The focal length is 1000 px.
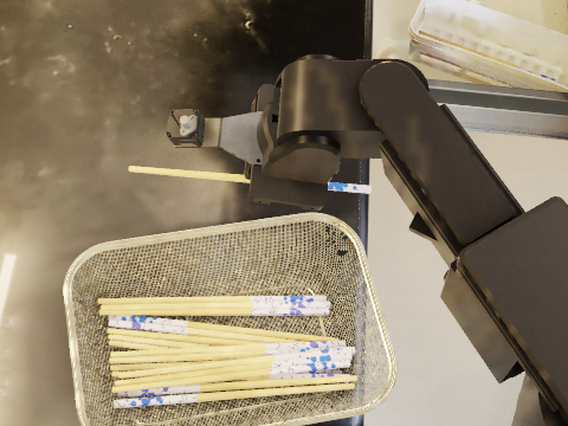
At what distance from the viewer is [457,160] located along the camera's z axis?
68.9 centimetres

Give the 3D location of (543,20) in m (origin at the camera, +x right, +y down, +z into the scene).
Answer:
(0.391, -0.290, 1.511)

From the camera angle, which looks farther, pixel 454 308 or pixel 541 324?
pixel 454 308

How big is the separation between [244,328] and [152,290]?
101 millimetres

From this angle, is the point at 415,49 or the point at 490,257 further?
the point at 415,49

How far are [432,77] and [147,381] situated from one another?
70.2 centimetres

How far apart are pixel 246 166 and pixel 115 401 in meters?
0.262

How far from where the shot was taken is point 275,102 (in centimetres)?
78.8

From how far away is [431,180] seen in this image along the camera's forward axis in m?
0.687

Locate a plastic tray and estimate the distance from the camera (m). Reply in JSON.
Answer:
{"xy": [452, 18], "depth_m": 1.458}

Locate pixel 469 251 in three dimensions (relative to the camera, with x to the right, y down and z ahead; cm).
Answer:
(11.9, 2.5, 64.2)

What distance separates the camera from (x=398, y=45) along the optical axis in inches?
57.61

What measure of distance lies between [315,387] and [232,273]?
0.480 ft

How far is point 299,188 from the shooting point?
0.827 m

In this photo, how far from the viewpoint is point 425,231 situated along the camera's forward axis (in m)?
0.714

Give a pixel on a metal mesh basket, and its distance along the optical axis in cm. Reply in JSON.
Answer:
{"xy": [375, 304], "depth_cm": 94.2}

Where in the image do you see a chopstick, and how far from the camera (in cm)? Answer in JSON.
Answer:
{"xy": [225, 178], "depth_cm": 92.8}

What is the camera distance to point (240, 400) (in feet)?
3.112

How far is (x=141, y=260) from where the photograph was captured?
977 millimetres

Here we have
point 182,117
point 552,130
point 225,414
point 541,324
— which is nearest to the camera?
point 541,324
